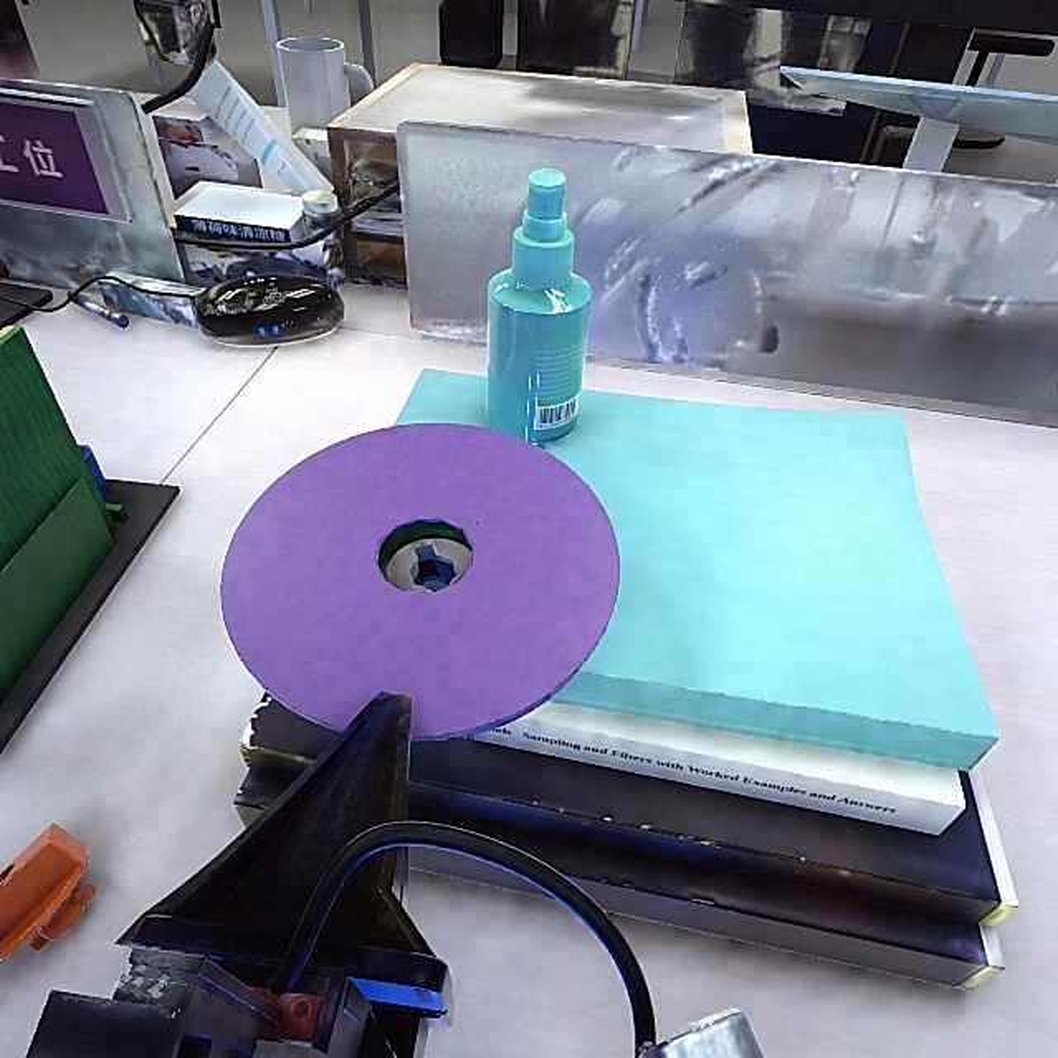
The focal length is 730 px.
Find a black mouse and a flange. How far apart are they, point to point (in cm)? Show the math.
Black mouse: pixel (227, 321), depth: about 57.4 cm
Flange: pixel (323, 539), depth: about 24.6 cm
Offset in the image plane: about 23.6 cm
Depth offset = 57.4 - 24.6 = 32.8 cm
Total distance = sqrt(offset in the image plane^2 + depth offset^2) = sqrt(23.6^2 + 32.8^2) = 40.4 cm
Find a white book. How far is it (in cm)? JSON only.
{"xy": [696, 759], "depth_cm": 27.1}
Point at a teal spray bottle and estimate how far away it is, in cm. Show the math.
Pixel: (539, 329)
Opposite edges: (487, 305), (591, 307)
Size in the image = sqrt((591 - 487)^2 + (307 - 305)^2) = 104 px
Physical size: about 4.5 cm
Distance from the camera = focal length * physical size / size in the image = 730 * 4.5 / 104 = 31.6 cm
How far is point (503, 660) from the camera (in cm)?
21.8
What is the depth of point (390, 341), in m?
0.613
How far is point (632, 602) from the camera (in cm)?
28.7
